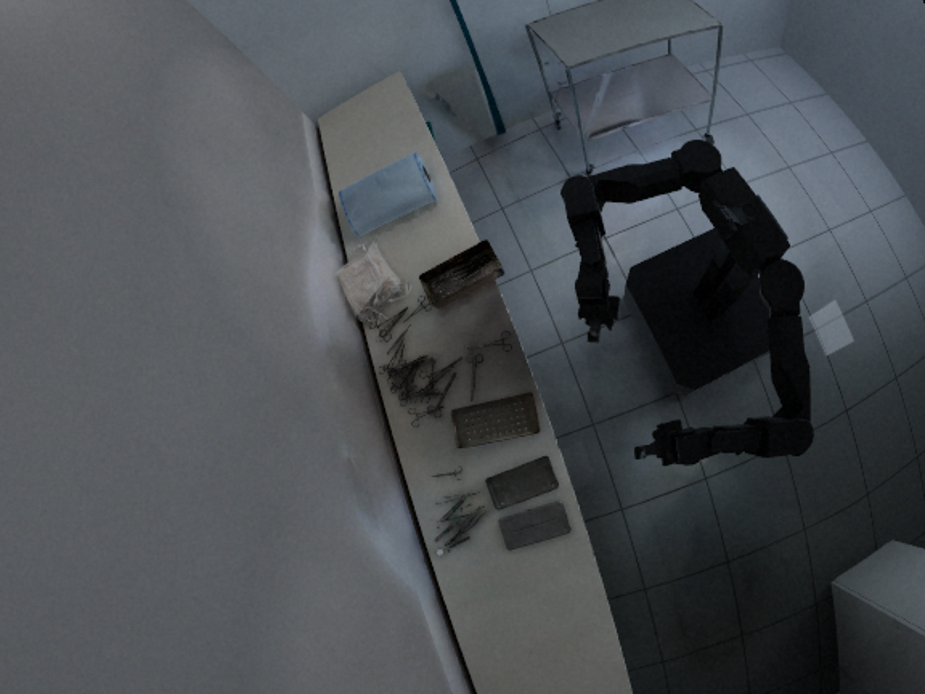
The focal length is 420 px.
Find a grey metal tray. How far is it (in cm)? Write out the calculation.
Pixel: (517, 482)
Edges: (489, 495), (553, 471)
Span in the image = √((553 − 489)² + (495 − 471)²) = 68 px
True span ≈ 20.4 cm
Depth = focal length × true span ÷ span in the image = 420 × 20.4 ÷ 68 = 126.0 cm
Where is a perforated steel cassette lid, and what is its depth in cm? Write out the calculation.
Pixel: (503, 416)
Edges: (452, 429), (537, 412)
Span in the image = √((537 − 452)² + (429 − 412)²) = 87 px
True span ≈ 27.1 cm
Depth = focal length × true span ÷ span in the image = 420 × 27.1 ÷ 87 = 130.8 cm
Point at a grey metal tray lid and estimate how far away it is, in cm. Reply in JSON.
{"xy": [554, 526], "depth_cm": 113.8}
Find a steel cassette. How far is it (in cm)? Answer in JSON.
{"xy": [444, 270], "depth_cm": 140.7}
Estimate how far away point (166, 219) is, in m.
0.751
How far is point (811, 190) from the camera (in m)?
1.582
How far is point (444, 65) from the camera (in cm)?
175.4
